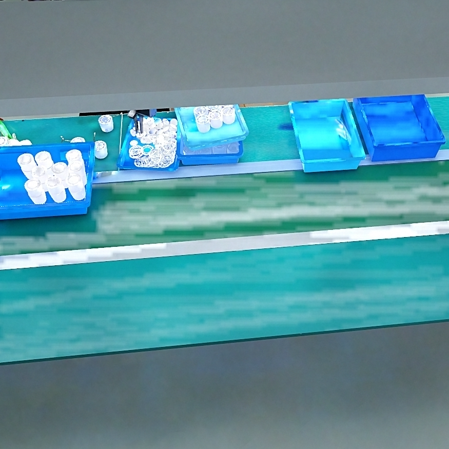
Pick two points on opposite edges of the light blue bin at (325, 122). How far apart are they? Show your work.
Actual size ≈ 27.6 cm
Edge pixels: (296, 141), (356, 127)
Size in the image = √((356 - 296)² + (141 - 127)²) = 62 px
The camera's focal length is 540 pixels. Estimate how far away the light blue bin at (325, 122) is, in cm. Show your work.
Depth = focal length × actual size / size in the image = 540 × 27.6 / 62 = 240.4 cm
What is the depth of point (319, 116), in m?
2.49
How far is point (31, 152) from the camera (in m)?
2.18
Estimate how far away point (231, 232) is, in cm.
207.8
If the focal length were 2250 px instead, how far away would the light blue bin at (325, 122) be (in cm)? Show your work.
Depth = focal length × actual size / size in the image = 2250 × 27.6 / 62 = 1001.6 cm
